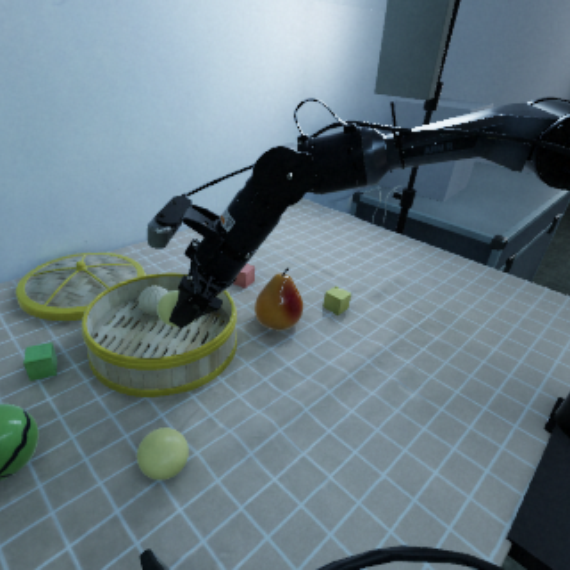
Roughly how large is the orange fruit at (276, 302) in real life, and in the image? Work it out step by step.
Actual span: about 8.5 cm
Opposite edges: (267, 281), (289, 329)
Span in pixels = sqrt((289 - 267)^2 + (329 - 281)^2) = 53 px
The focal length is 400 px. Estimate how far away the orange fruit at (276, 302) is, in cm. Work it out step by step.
Distance = focal length * actual span / span in pixels = 400 * 8.5 / 53 = 64.2 cm
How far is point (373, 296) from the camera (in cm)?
76.2
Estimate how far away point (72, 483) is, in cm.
41.8
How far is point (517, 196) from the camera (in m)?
1.49
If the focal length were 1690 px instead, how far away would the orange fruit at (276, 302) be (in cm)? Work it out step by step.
Distance = focal length * actual span / span in pixels = 1690 * 8.5 / 53 = 271.0 cm
